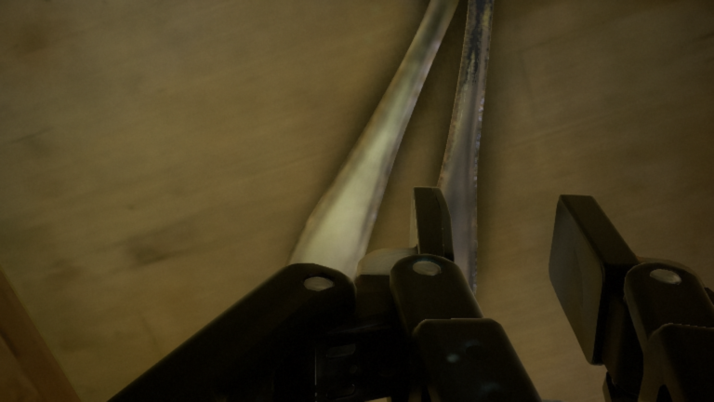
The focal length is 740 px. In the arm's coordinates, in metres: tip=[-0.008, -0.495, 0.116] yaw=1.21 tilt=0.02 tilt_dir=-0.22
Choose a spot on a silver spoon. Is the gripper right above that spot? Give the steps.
Silver spoon: at (339, 247)
Where the gripper would land: (470, 147)
Gap right in the picture ≈ -0.038 m
Gap up in the picture ≈ -0.039 m
Picture right, in the arm's axes = (cos(yaw), sin(yaw)) = (cos(1.21), sin(1.21)) = (0.353, 0.936)
Picture up, in the arm's axes = (-sin(yaw), cos(yaw)) = (-0.936, 0.353)
Move = gap right * picture right + gap up * picture up = -0.038 * (0.353, 0.936) + (-0.039) * (-0.936, 0.353) = (0.023, -0.049) m
Target = tip + move = (-0.008, -0.495) + (0.023, -0.049) = (0.015, -0.544) m
Length of the move = sqrt(0.023^2 + (-0.049)^2) = 0.054 m
Lined up (within 0.02 m)? 0.054 >= 0.02, so no
